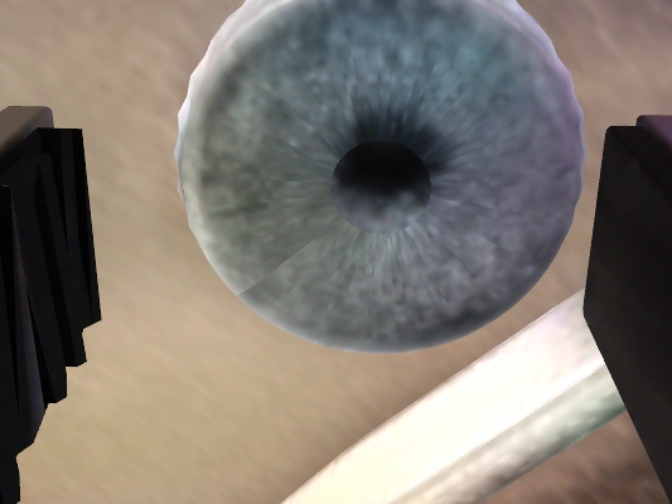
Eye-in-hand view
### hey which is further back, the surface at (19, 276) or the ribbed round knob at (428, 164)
The ribbed round knob at (428, 164)

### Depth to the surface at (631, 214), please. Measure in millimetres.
72 millimetres

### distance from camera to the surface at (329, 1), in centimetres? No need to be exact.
8 centimetres

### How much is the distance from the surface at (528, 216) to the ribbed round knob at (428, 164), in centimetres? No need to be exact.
1 centimetre

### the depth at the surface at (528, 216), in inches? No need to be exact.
4 inches

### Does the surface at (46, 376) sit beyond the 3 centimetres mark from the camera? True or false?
True

